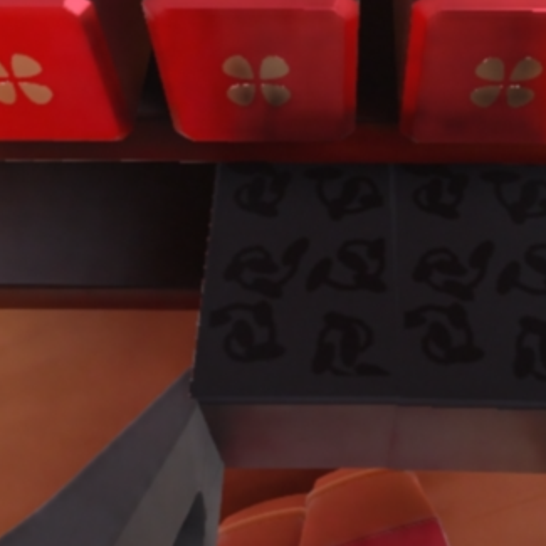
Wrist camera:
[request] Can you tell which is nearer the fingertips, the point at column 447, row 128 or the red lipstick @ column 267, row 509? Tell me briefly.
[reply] Go with the point at column 447, row 128.
